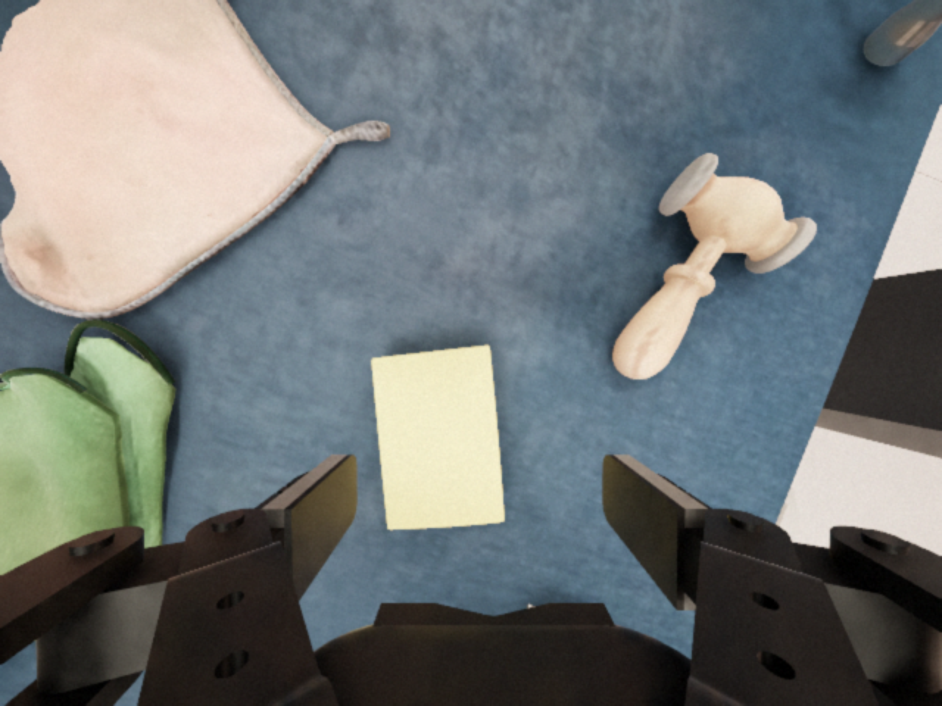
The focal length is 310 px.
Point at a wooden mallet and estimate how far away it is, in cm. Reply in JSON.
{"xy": [732, 202], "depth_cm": 15.9}
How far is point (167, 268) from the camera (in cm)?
18.8
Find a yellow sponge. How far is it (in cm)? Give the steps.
Position in the image: (459, 427)
Edge pixels: (430, 351), (446, 526)
Apparent span = √((446 - 430)² + (526 - 351)²) = 176 px
Actual span ≈ 9.9 cm
Distance = focal length · actual span / apparent span = 310 · 9.9 / 176 = 17.4 cm
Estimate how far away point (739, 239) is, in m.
0.164
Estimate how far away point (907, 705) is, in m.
0.046
